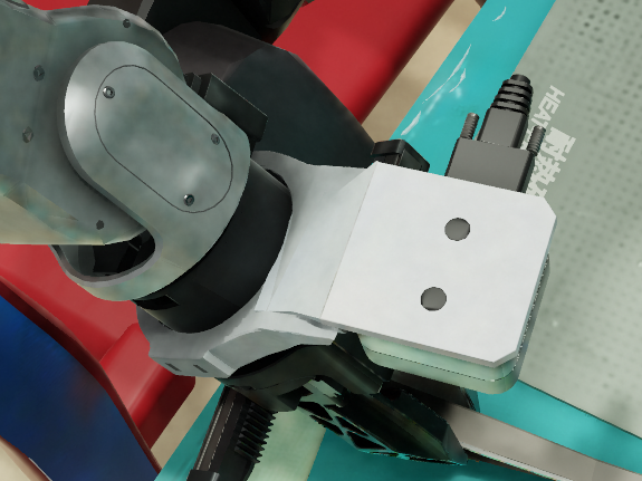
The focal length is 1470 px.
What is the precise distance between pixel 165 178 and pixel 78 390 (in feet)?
1.295

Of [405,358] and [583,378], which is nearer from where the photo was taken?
[405,358]

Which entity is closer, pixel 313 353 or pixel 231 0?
pixel 313 353

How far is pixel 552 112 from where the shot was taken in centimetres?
54.6

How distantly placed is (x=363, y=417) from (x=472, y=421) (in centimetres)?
5.3

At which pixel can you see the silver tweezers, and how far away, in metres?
(487, 448), 0.467 metres

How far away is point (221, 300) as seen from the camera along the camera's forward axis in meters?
0.382

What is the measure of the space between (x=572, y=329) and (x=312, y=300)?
0.545 ft

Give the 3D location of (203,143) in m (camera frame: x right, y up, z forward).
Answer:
(-0.029, 0.024, 0.360)

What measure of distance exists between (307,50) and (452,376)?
566 millimetres

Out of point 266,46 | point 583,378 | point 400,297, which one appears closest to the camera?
point 400,297

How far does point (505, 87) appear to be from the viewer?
15.27 inches

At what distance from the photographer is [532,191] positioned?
53.2 cm

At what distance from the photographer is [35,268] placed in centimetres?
86.0

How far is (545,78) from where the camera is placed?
553mm

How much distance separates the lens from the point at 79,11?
0.345 m

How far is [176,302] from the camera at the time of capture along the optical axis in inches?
15.02

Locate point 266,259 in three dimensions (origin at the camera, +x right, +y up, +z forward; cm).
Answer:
(-1.4, -0.5, 38.3)
